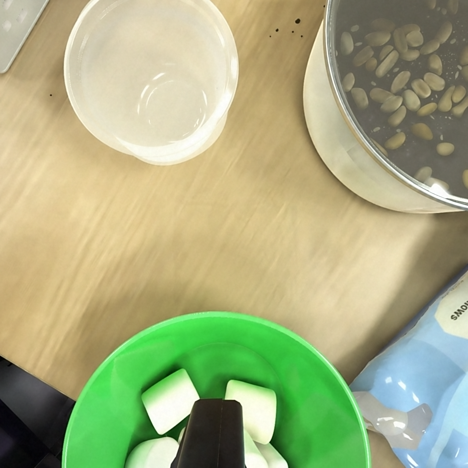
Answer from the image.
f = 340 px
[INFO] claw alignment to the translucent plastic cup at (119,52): Left: 68 mm, up: 163 mm.
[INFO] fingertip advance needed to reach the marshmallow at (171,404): 131 mm.
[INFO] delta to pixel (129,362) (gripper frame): Left: 56 mm, down: 25 mm, forward: 120 mm.
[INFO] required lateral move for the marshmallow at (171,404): Left.
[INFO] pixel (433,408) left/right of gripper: Right.
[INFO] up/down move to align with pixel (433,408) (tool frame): Down: 49 mm.
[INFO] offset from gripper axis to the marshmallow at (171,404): Left: 34 mm, down: 54 mm.
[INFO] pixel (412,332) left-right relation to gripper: Right.
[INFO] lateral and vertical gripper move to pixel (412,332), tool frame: Right: 121 mm, down: 15 mm.
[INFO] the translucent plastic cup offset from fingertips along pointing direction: 134 mm.
